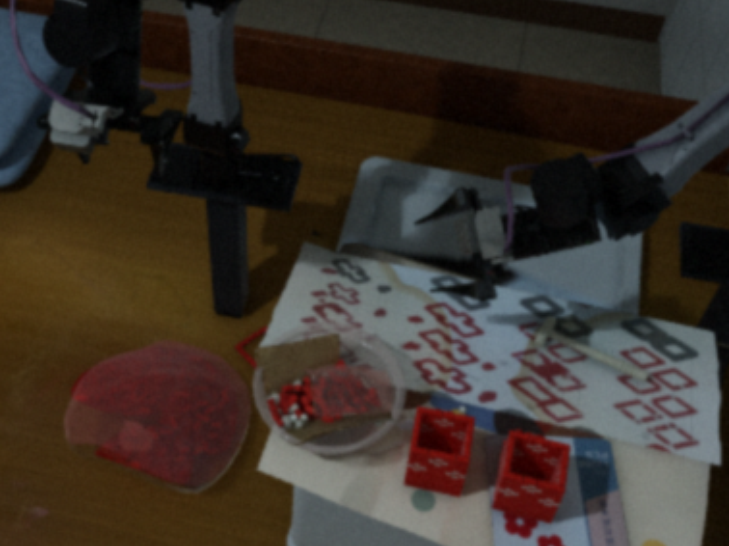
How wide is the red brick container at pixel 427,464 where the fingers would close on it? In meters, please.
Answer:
0.07
